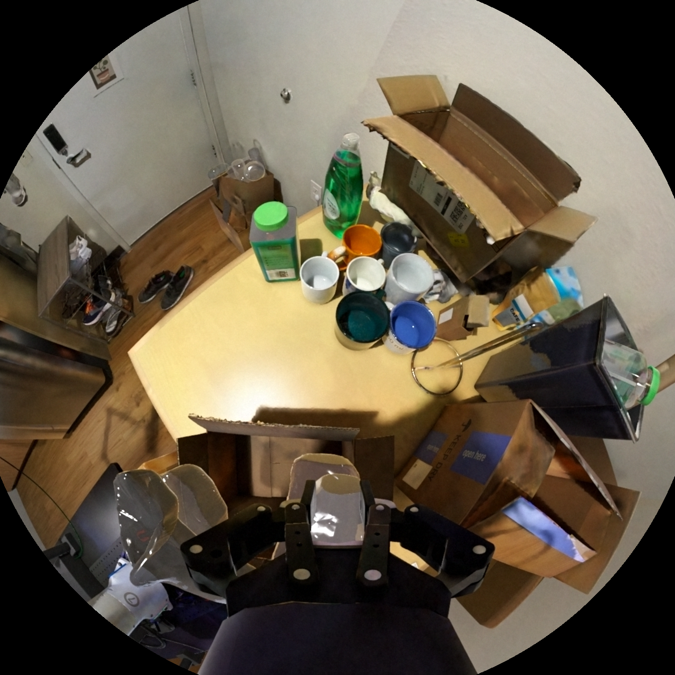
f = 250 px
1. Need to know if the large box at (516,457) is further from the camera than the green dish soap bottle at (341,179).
No.
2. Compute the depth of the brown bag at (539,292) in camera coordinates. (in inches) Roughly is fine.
16 inches.
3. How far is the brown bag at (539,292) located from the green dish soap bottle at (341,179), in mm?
470 millimeters.
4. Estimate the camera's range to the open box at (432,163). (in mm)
277 millimeters.
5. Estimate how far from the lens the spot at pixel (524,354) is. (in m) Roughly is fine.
0.40 meters.
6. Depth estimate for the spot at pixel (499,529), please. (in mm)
187 millimeters.
